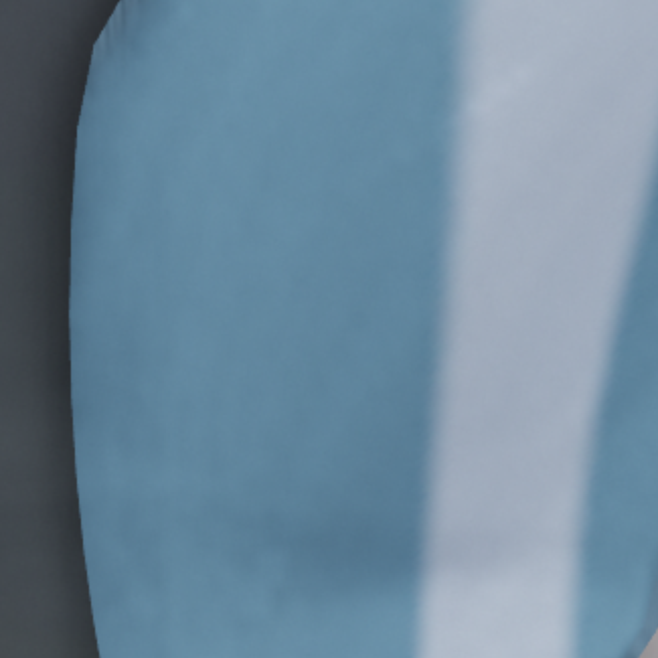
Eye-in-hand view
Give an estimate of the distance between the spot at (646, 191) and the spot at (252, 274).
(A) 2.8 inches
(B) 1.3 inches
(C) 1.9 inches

B

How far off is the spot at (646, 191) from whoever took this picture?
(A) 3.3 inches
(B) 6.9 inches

A

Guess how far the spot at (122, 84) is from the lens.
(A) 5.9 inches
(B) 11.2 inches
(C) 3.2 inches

C

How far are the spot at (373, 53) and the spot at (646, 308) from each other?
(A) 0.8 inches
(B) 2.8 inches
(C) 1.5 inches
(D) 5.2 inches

C

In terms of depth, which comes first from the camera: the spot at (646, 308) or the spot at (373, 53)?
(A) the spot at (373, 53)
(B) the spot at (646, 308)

A

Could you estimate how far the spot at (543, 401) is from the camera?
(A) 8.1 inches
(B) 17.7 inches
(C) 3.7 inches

C

